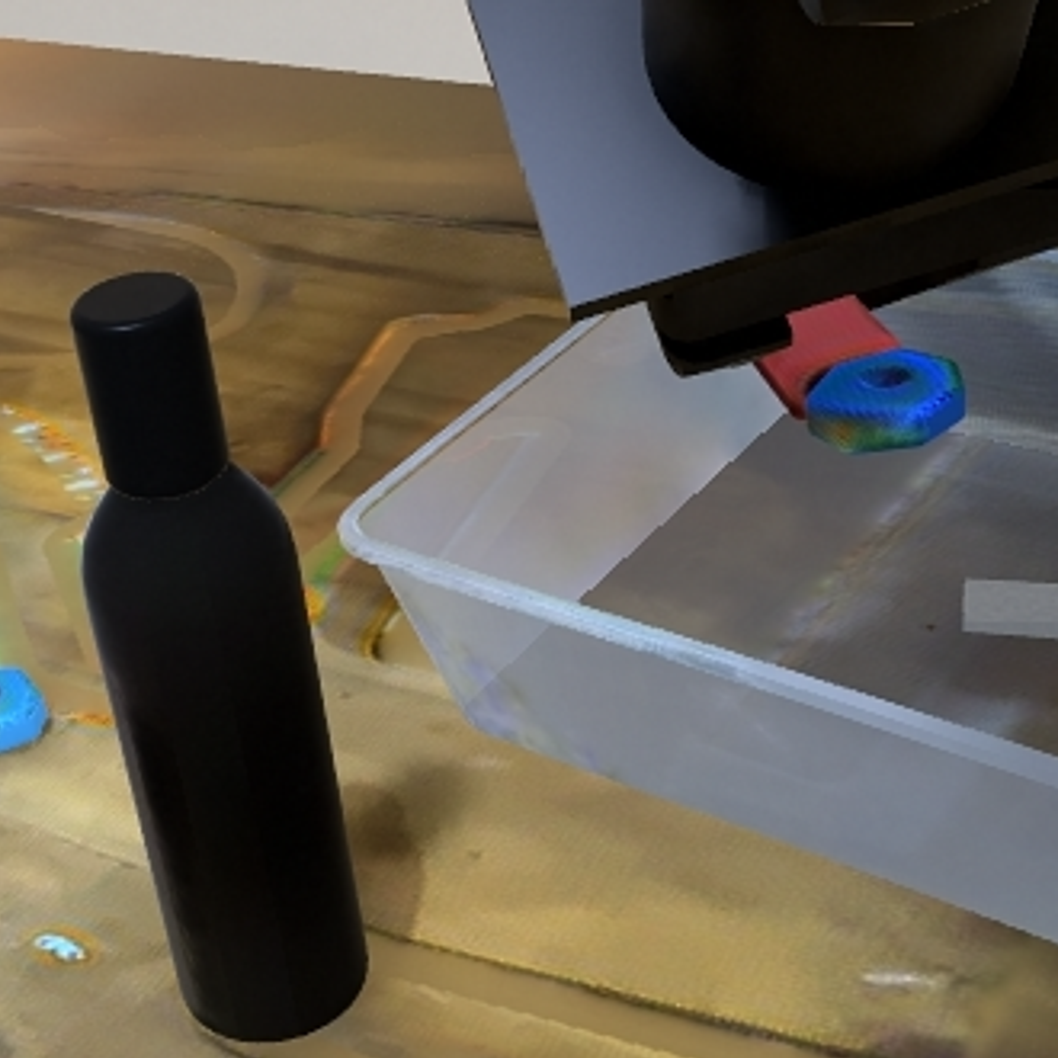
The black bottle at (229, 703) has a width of 0.04 metres.
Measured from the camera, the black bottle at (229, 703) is 0.35 metres away.
